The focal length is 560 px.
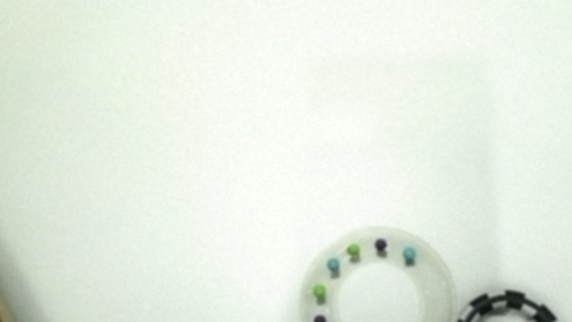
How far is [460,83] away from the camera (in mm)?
346

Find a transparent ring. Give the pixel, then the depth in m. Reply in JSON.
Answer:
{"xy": [396, 253], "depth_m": 0.288}

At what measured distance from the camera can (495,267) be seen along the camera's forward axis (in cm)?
29.9

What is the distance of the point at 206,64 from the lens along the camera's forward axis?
372 millimetres

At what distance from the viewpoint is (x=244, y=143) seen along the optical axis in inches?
13.67

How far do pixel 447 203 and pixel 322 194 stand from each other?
7.3 cm

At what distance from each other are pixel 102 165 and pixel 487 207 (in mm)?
228

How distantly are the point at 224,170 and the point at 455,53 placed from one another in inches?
6.45

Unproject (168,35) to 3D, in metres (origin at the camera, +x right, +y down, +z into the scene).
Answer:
(-0.075, -0.081, 0.384)

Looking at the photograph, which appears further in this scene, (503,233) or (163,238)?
(163,238)

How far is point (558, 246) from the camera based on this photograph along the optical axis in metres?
0.299

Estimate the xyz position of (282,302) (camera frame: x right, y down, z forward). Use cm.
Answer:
(-0.1, 7.7, 30.7)

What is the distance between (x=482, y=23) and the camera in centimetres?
36.1

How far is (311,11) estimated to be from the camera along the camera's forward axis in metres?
0.379

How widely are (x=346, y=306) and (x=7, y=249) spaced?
0.634ft

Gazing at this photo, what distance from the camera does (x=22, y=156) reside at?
0.362 meters

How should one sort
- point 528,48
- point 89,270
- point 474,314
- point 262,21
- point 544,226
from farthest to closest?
point 262,21 > point 528,48 > point 89,270 > point 544,226 > point 474,314

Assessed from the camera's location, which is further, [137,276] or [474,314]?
[137,276]
